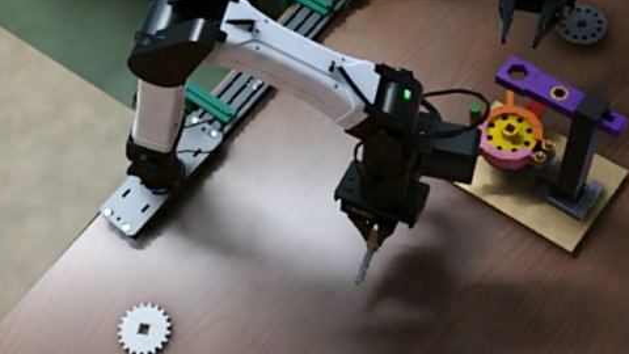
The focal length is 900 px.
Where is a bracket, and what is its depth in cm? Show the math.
Position in the image: (568, 98)
Opposite edges: (502, 68), (577, 106)
Size in the image = sqrt((577 - 502)**2 + (106 - 68)**2) = 84 px
Real size ~ 9.5 cm
Distance = focal length * real size / size in the image = 900 * 9.5 / 84 = 101.8 cm
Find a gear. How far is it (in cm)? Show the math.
Position in the image: (134, 331)
Opposite edges: (137, 306), (152, 353)
Size in the image = sqrt((152 - 137)**2 + (353 - 306)**2) = 49 px
Real size ~ 6.9 cm
Distance = focal length * real size / size in the image = 900 * 6.9 / 49 = 126.7 cm
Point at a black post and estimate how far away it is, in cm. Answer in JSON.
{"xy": [562, 193], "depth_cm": 115.3}
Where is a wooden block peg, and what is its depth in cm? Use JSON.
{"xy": [371, 249], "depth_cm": 114.7}
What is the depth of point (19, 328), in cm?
124.8
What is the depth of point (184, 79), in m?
0.94
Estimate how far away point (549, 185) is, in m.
1.17
